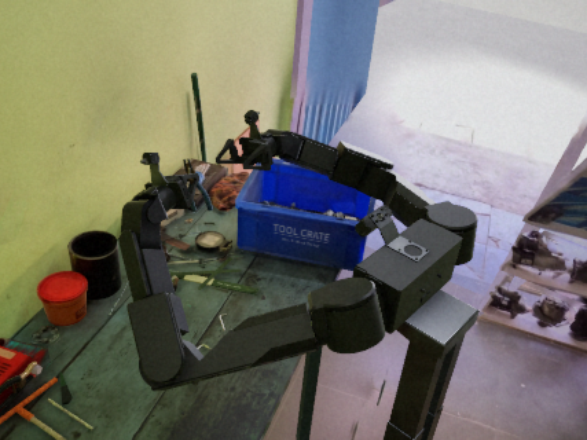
[INFO] distance between point <88, 264> and the black cylinder at pixel <101, 261>: 0.1 ft.
[INFO] the round dark-rimmed disc at pixel <213, 246> z-depth: 5.9 ft.
[INFO] measured depth of the orange grease tub at pixel <62, 311>: 4.9 ft.
[INFO] which nearer point <256, 216> vs point <55, 323>: Point <55, 323>.
[INFO] farther of the black cylinder at pixel <101, 261> and point <204, 184>: Point <204, 184>.
